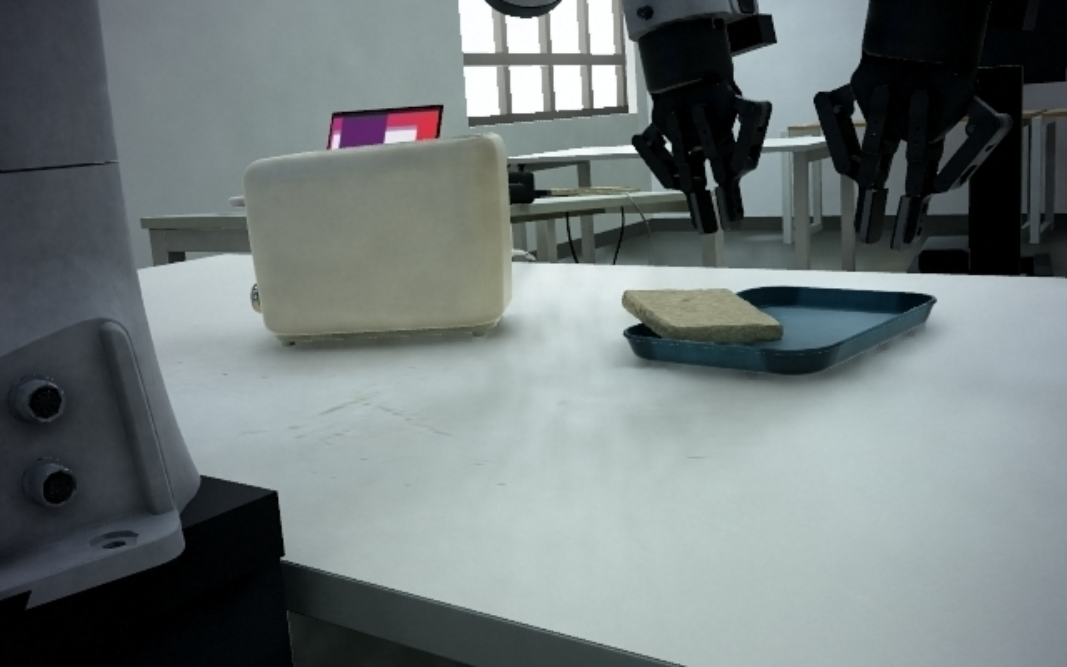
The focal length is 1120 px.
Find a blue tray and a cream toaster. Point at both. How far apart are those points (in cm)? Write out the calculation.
Blue tray: at (849, 325), depth ≈ 88.7 cm
Cream toaster: at (432, 242), depth ≈ 93.6 cm
Gap across the image ≈ 34.0 cm
Depth gap = 93.6 - 88.7 = 4.9 cm
Distance = sqrt(gap across the image^2 + depth gap^2) = sqrt(34.0^2 + 4.9^2) = 34.4 cm
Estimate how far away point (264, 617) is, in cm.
47.1
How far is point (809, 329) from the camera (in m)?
0.885
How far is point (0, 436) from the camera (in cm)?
38.2
